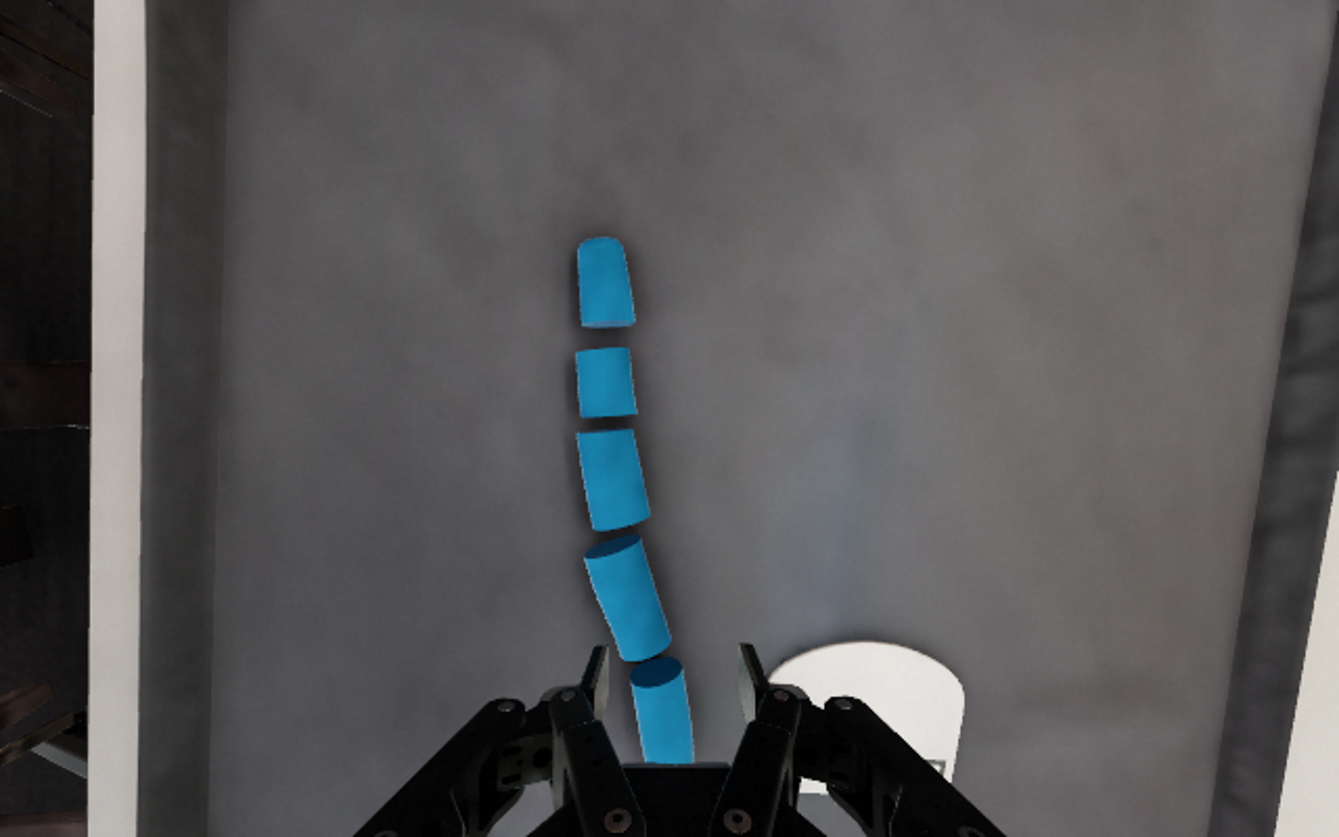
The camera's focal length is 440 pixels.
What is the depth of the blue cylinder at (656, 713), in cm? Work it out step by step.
Physical size ≈ 2.7 cm
Opposite edges: (636, 717), (687, 708)
Size in the image = √((687 − 636)² + (717 − 708)²) = 52 px
Depth = focal length × physical size ÷ size in the image = 440 × 2.7 ÷ 52 = 22.8 cm
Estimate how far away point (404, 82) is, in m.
0.22
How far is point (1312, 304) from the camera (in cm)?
25.2
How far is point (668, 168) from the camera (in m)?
0.23
